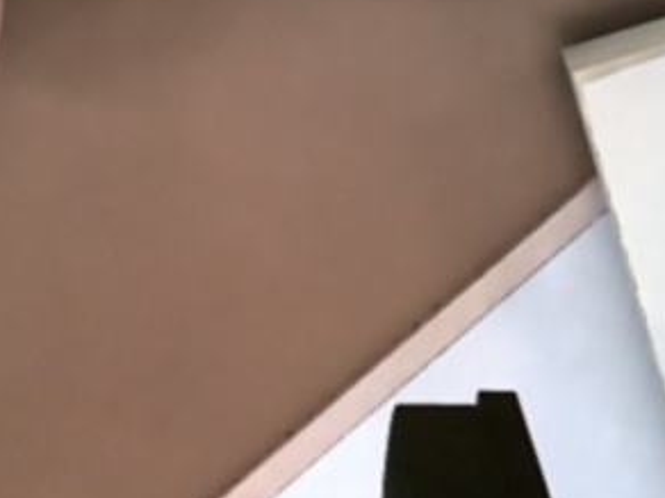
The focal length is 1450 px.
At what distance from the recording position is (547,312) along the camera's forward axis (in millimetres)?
373

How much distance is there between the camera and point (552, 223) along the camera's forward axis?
36.2 cm

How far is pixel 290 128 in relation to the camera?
1.143 feet

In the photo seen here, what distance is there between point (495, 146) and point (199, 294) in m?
0.084

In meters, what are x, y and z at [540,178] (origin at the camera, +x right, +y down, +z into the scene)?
(0.051, -0.017, 0.359)

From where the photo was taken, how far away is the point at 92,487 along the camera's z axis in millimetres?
401

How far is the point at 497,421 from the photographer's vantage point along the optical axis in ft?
0.563

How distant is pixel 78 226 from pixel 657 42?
0.145 meters

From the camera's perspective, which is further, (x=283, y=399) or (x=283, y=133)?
(x=283, y=399)

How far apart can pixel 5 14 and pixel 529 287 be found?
0.146 m

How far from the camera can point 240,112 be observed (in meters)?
0.346

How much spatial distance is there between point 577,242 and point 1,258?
5.68 inches

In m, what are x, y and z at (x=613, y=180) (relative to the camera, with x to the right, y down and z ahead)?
(0.063, -0.015, 0.333)

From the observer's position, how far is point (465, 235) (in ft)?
1.200

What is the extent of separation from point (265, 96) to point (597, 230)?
89mm

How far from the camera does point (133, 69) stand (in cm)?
33.9

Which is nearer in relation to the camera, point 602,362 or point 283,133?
point 283,133

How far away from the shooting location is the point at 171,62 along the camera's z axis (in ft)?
1.110

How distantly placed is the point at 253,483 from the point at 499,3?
149 millimetres

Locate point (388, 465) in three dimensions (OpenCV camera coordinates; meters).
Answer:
(0.006, 0.025, 0.169)
